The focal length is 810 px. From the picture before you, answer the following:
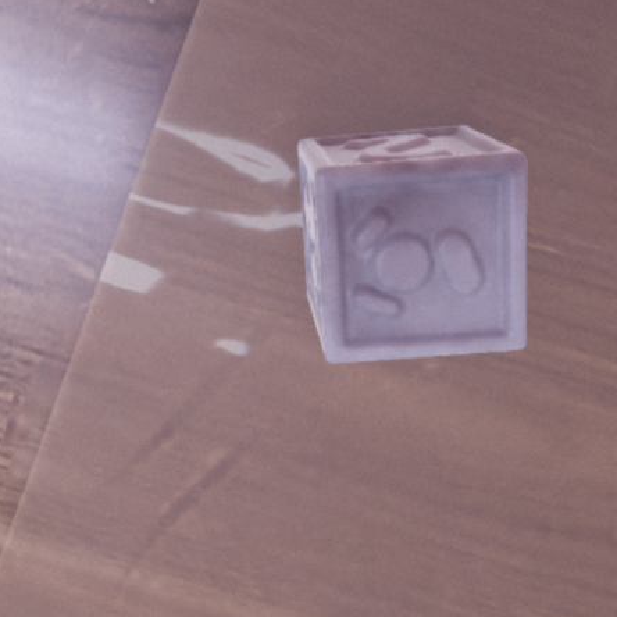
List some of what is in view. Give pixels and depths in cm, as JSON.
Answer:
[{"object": "carved block", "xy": [424, 210], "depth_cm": 20.5}]

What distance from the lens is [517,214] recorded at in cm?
20.6

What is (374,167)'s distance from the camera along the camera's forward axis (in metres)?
0.20

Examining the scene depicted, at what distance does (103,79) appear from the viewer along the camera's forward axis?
9.30 inches

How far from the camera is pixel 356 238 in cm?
20.5

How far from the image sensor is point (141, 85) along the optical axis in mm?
238

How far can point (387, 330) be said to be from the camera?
8.50 inches

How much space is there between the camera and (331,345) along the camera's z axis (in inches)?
8.42
